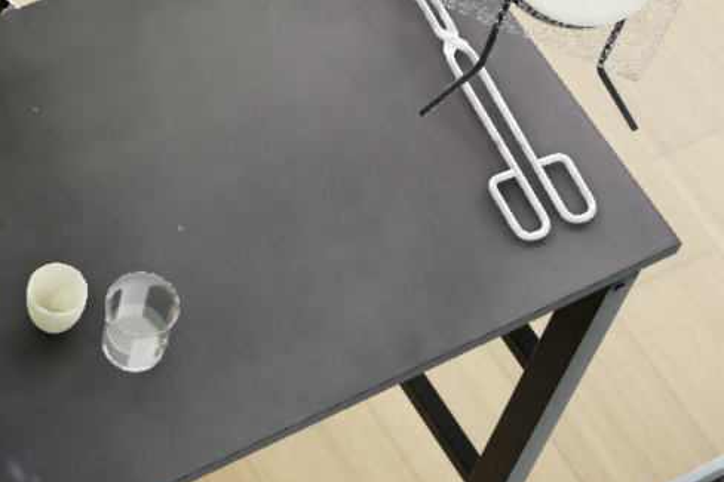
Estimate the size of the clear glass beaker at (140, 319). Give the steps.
Physical span ≈ 7.4 cm
Opposite edges: (136, 372), (145, 271)
Apparent span = sqrt((145 - 136)^2 + (372 - 271)^2) = 101 px
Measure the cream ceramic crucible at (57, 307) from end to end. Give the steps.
Physical span ≈ 4.8 cm
Opposite edges: (57, 264), (57, 332)
Apparent span = 332 - 264 = 68 px
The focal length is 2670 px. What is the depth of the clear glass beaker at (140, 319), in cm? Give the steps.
Distance = focal length * physical span / apparent span = 2670 * 7.4 / 101 = 195.6 cm
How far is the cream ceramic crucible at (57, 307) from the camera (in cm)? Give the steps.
Distance = focal length * physical span / apparent span = 2670 * 4.8 / 68 = 188.5 cm
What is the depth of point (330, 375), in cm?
192.1
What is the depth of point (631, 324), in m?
2.86
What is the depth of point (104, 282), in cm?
193.9
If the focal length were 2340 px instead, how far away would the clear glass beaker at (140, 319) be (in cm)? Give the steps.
Distance = focal length * physical span / apparent span = 2340 * 7.4 / 101 = 171.4 cm
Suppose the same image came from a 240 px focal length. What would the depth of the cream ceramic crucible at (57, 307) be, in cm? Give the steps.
Distance = focal length * physical span / apparent span = 240 * 4.8 / 68 = 16.9 cm
